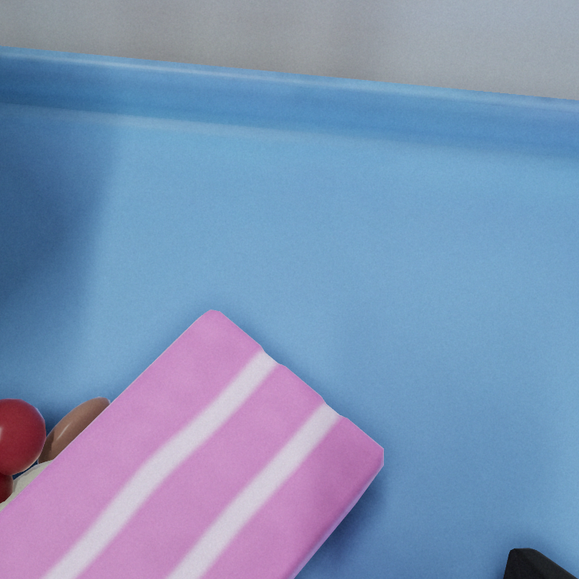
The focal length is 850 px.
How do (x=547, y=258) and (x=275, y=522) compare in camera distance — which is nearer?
(x=275, y=522)

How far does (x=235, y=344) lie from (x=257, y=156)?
0.182 feet

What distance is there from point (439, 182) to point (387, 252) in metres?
0.018

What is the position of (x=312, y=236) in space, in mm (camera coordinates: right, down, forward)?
(4, -9, 149)

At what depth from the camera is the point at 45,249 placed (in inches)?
5.64

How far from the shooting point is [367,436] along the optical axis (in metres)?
0.107

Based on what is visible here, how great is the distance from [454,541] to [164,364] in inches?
2.06

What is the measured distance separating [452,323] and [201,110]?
2.31 inches

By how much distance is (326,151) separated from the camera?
0.158 m

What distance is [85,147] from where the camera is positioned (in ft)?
0.502

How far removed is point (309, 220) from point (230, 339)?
4.6 cm

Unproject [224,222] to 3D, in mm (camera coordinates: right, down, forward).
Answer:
(-11, -12, 149)

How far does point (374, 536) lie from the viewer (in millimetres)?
128

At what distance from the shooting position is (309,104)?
0.155 meters

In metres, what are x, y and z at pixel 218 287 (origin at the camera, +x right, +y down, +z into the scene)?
(-0.012, 0.000, 0.143)

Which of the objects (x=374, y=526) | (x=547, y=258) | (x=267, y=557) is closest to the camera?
(x=267, y=557)

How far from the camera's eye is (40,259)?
0.467 feet

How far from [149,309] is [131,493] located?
45 mm

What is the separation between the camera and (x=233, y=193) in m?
0.152

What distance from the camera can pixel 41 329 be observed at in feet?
0.448

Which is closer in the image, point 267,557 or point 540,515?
point 267,557

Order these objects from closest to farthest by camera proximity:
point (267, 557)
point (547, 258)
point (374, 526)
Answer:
point (267, 557) < point (374, 526) < point (547, 258)

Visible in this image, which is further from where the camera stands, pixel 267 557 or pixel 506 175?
pixel 506 175
